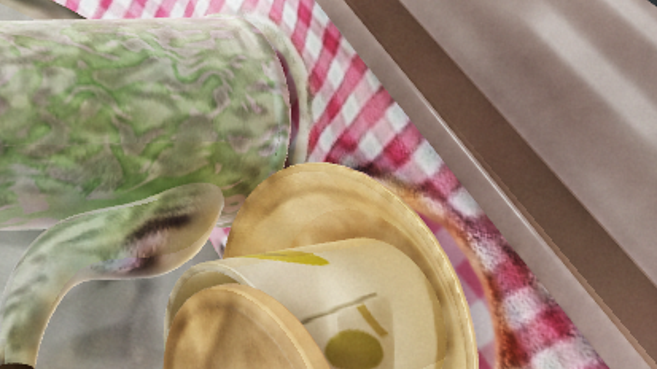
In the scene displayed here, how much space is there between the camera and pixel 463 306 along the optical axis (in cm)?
23.8

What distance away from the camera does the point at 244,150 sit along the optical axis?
31.6 centimetres

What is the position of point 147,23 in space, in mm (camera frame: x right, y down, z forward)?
(-92, -82, 306)

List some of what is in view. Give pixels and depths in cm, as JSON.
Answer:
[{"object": "green patterned teapot", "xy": [66, 124], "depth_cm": 25.1}]

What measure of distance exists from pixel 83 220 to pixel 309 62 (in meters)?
0.149

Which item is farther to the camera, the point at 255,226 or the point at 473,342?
the point at 255,226

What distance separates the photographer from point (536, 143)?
251 millimetres

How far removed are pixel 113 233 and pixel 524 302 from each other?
0.172 m

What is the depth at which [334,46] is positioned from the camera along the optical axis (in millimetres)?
317

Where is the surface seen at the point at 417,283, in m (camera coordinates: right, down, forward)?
(0.037, 0.043, 0.275)

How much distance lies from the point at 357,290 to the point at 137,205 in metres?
0.109

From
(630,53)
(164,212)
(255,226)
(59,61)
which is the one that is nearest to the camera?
(630,53)

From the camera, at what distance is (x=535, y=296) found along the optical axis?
258mm

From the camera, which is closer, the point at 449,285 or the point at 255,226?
the point at 449,285

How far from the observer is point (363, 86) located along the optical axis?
301 mm

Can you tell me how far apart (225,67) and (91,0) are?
7.98 inches

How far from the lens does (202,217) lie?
29.9 centimetres

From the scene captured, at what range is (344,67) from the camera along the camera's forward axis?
1.030 ft
